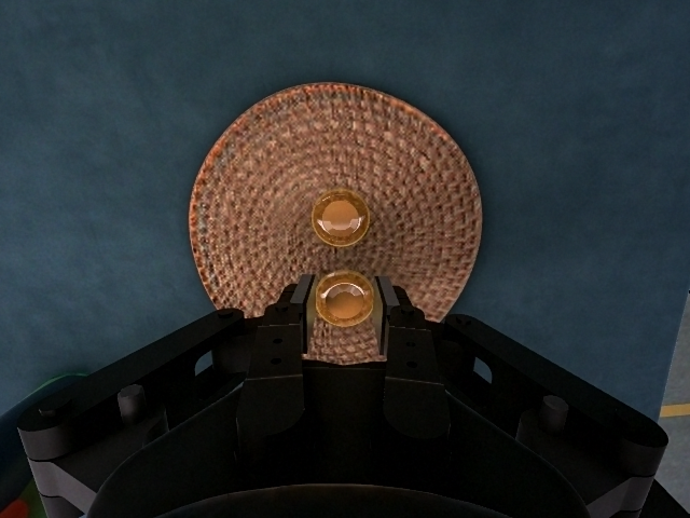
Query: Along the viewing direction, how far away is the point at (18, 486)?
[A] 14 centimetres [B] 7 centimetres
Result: [A]
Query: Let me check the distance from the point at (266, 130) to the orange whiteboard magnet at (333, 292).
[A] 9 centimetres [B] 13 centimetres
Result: [A]
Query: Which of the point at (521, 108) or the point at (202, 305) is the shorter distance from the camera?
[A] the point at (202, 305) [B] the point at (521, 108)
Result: [B]
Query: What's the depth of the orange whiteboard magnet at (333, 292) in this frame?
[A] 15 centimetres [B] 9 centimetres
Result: [A]
